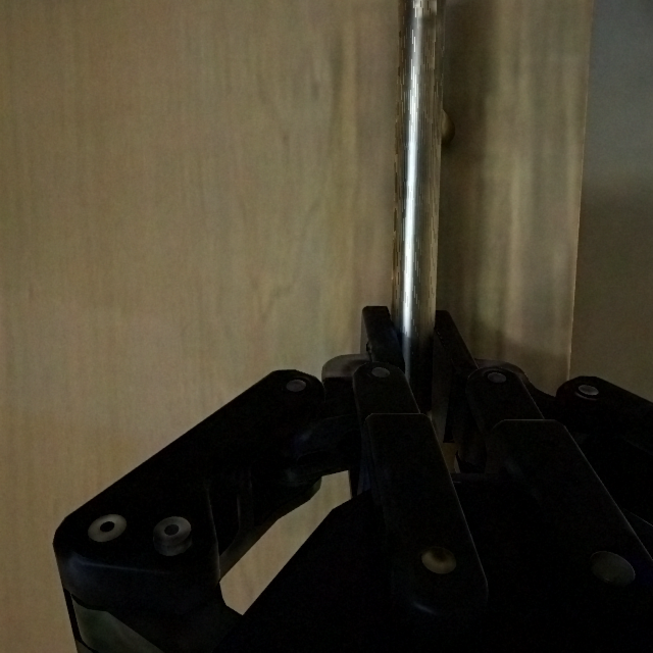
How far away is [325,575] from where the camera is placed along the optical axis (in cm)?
8.0

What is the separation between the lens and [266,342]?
0.208m

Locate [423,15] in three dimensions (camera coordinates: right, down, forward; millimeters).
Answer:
(24, -76, 142)

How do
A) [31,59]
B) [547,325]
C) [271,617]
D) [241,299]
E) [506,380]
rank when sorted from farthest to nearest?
[31,59]
[241,299]
[547,325]
[506,380]
[271,617]

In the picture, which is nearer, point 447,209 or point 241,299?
point 447,209

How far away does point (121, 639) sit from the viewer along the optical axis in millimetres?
82

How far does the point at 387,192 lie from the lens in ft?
0.609

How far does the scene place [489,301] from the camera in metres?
0.177

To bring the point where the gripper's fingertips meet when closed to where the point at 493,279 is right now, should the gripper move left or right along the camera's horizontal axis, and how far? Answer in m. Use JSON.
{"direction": "right", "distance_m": 0.028}

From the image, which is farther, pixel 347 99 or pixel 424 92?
pixel 347 99

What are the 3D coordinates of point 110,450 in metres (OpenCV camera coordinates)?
(-0.090, 0.052, 0.242)

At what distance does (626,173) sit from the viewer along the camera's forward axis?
29.99 inches

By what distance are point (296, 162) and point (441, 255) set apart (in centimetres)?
5.9

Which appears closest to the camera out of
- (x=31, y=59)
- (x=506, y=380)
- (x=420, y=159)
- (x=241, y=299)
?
(x=506, y=380)

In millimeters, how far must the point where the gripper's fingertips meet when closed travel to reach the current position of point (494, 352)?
30

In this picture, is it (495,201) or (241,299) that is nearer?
(495,201)

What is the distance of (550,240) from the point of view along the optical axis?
169mm

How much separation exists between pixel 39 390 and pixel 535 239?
0.212 metres

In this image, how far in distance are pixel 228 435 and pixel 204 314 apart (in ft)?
0.390

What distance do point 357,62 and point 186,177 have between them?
0.243ft

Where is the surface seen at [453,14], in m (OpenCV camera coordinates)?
(0.038, -0.092, 0.172)

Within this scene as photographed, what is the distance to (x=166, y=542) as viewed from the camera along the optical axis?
0.259ft

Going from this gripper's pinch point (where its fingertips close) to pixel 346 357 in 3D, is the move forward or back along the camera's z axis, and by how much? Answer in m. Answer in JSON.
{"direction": "back", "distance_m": 0.030}

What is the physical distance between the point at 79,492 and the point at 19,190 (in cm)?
13.2

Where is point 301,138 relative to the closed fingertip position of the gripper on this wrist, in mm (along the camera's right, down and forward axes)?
(-31, -66, 23)

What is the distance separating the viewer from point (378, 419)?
0.102 meters

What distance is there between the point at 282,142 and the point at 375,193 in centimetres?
3.8
